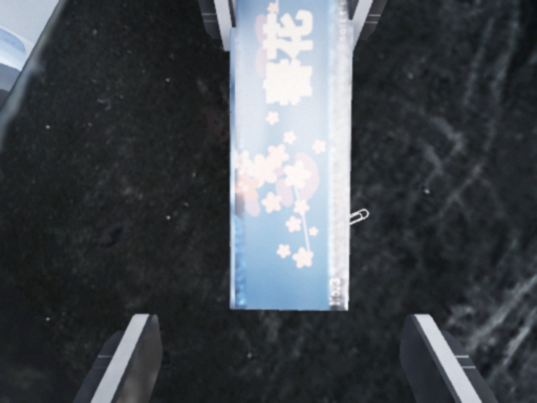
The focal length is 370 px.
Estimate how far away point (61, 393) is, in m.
0.32
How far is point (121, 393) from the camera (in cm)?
9.6
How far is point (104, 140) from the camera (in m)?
0.29
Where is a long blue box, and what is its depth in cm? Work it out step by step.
Pixel: (275, 68)
Edges: (229, 155), (350, 155)
Size in pixels = 350 − 229 = 121 px
Actual size ≈ 4.9 cm
Depth = focal length × actual size ÷ size in pixels = 370 × 4.9 ÷ 121 = 15.0 cm
